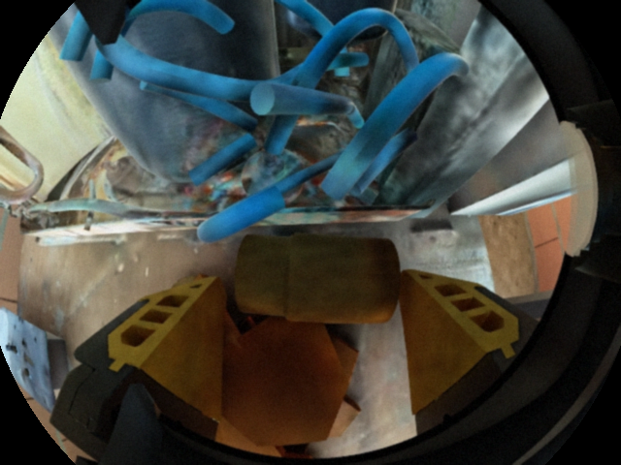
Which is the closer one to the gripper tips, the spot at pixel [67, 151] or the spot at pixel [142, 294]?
The spot at pixel [142, 294]
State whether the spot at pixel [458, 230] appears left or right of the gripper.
Right
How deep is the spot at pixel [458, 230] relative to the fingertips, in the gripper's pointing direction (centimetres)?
4.5 cm
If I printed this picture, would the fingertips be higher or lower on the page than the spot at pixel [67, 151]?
Lower
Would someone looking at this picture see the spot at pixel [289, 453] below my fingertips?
Yes
